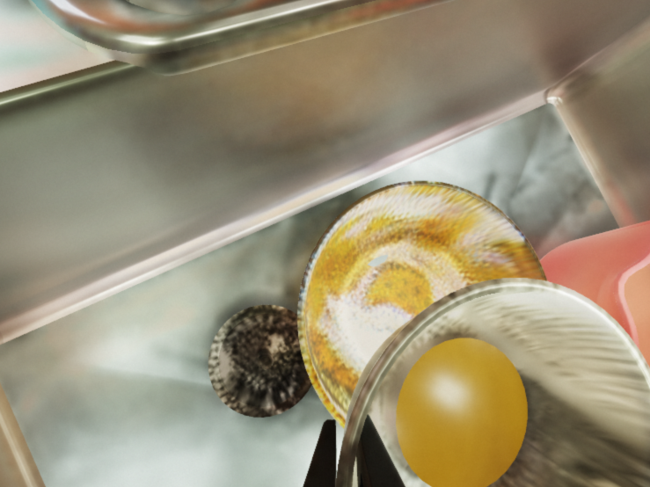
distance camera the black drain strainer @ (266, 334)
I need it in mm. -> 252 mm from the camera.
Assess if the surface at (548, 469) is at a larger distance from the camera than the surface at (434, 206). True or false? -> false
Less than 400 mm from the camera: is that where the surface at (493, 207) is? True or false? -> true
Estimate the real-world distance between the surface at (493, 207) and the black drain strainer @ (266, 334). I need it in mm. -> Approximately 179 mm.
